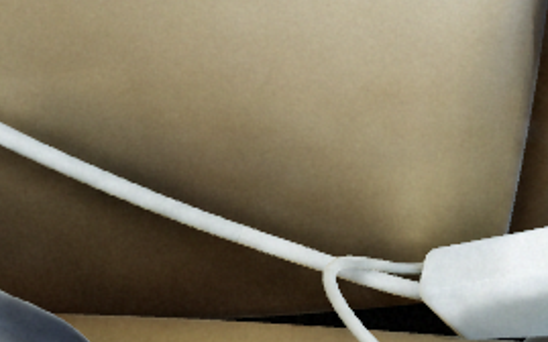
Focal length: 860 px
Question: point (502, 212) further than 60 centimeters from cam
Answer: No

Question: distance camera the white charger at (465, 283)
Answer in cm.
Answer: 28.3 centimeters

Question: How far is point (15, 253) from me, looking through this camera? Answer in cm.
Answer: 32.5 centimeters

